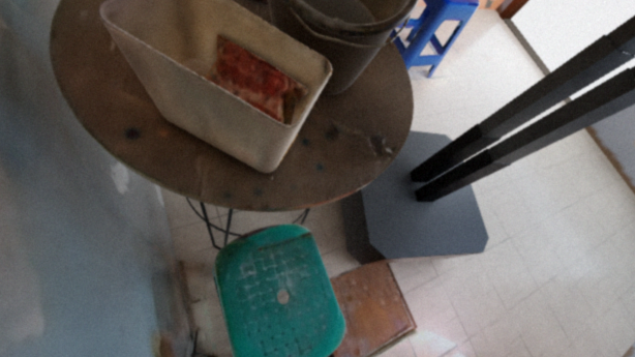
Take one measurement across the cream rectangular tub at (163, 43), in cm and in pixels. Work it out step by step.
Physical span ≈ 16.2 cm
Edges: (167, 119), (238, 4)
Span in pixels = √((238 - 167)² + (119 - 4)²) = 135 px
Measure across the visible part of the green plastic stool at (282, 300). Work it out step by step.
Physical span ≈ 24.9 cm
Edges: (225, 322), (330, 283)
Span in pixels = √((330 - 225)² + (322 - 283)²) = 112 px
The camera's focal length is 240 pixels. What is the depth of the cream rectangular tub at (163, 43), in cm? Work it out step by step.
Distance from the camera = focal length · physical span / span in pixels = 240 · 16.2 / 135 = 28.8 cm
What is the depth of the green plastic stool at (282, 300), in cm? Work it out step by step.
Distance from the camera = focal length · physical span / span in pixels = 240 · 24.9 / 112 = 53.4 cm
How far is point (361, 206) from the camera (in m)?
0.982
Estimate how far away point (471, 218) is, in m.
1.105
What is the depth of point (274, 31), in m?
0.270
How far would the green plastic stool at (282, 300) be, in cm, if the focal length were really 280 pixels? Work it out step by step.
Distance from the camera = focal length · physical span / span in pixels = 280 · 24.9 / 112 = 62.2 cm
